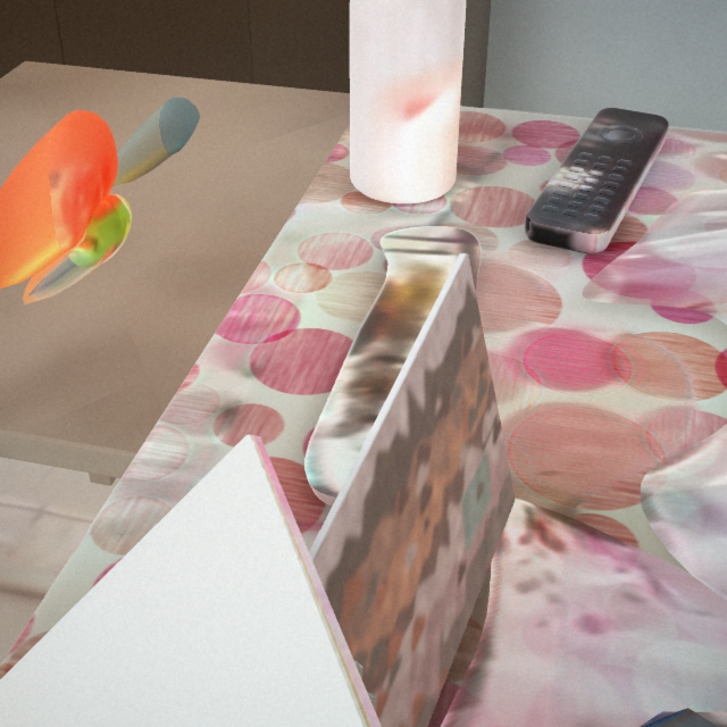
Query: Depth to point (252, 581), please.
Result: around 26.6 centimetres
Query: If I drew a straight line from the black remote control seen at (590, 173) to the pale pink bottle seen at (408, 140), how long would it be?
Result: around 12.4 centimetres
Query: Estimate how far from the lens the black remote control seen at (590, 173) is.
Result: around 70.9 centimetres
